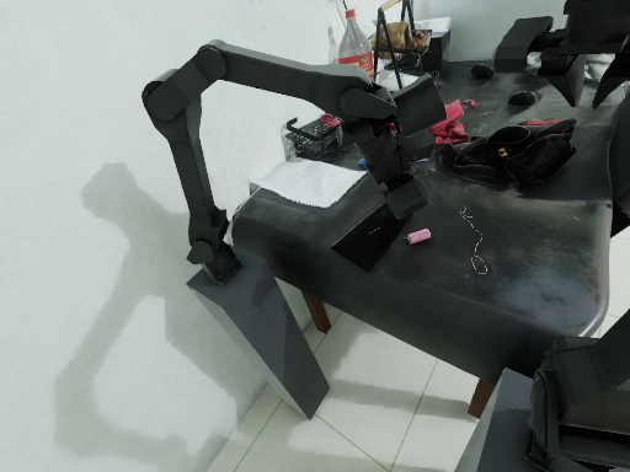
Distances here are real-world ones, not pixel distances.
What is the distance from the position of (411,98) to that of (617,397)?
0.368 meters

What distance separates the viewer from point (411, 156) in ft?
1.556

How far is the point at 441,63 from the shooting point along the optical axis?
1.240m

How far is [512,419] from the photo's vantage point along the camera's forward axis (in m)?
0.366

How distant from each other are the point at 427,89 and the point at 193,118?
1.088 feet

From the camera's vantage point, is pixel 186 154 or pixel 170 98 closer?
pixel 170 98

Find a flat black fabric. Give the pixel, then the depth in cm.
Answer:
(352, 248), 63.0 cm

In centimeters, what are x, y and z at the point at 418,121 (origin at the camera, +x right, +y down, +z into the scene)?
(14.2, -15.7, 39.9)

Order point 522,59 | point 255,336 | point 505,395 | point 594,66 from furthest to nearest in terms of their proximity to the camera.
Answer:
point 594,66 > point 255,336 > point 505,395 > point 522,59

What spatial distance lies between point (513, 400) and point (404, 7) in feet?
3.890

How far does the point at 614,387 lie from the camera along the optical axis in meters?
0.217

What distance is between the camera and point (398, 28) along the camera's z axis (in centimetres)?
94.8

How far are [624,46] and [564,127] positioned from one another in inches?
18.85

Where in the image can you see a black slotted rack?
(300,141)

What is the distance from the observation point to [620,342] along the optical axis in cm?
20.7

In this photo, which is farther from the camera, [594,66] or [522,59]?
[594,66]

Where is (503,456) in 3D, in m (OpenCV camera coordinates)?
(0.222, 0.260, 0.343)

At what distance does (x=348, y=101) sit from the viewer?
376 mm

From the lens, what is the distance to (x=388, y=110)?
15.02 inches

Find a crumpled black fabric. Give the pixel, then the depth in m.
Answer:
(502, 154), 0.697 m

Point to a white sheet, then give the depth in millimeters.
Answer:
(322, 180), 859 millimeters
